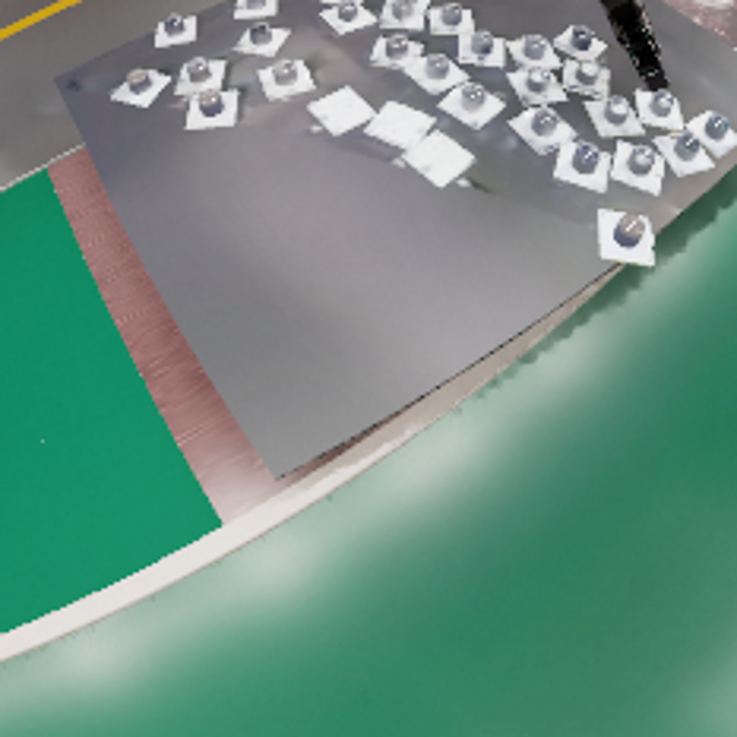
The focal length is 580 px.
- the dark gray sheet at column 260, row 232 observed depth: 15.2 inches.
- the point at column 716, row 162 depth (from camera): 16.1 inches.
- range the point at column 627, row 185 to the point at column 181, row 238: 13.3 inches.
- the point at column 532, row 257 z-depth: 14.9 inches.
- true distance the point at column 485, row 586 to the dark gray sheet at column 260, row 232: 11.0 inches.
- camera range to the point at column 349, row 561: 13.9 inches.
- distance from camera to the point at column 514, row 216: 15.4 inches.
